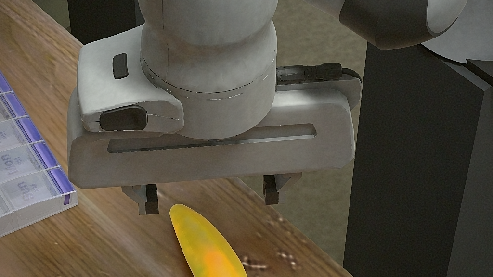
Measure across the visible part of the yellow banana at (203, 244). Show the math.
Real size ≈ 3.4 cm
Endpoints: (183, 254), (222, 235)
Size in pixels = √((222 − 183)² + (254 − 235)²) = 43 px
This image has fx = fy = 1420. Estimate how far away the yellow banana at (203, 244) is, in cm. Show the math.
Depth = focal length × real size ÷ size in pixels = 1420 × 3.4 ÷ 43 = 112.3 cm
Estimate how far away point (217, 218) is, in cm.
117.4
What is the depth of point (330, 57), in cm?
251.1
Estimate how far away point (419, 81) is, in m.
1.34
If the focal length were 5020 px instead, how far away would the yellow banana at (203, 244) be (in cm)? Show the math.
Depth = focal length × real size ÷ size in pixels = 5020 × 3.4 ÷ 43 = 396.9 cm
